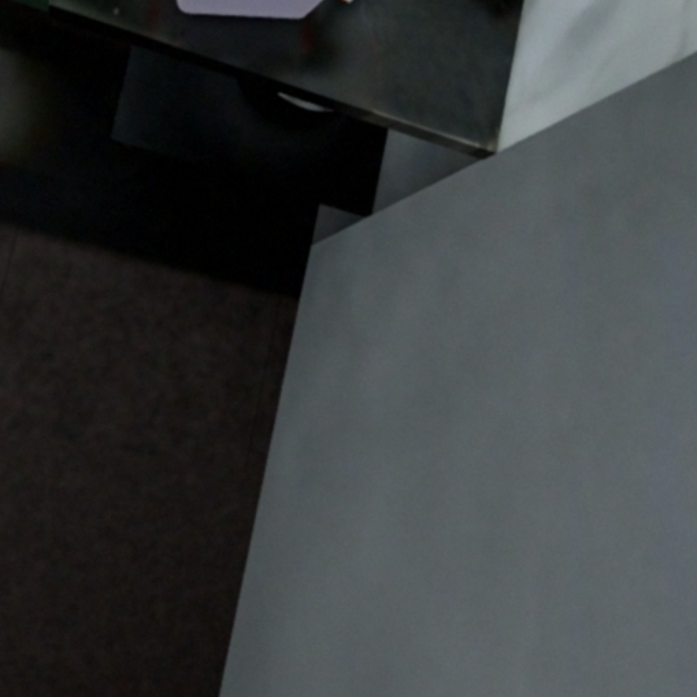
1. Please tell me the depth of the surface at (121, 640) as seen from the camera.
1.56 m
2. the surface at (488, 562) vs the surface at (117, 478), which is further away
the surface at (117, 478)
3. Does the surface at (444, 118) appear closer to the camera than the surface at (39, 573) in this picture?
yes
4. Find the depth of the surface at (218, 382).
1.65 m
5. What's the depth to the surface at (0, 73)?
1.50 m
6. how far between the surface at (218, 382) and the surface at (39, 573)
0.56 m
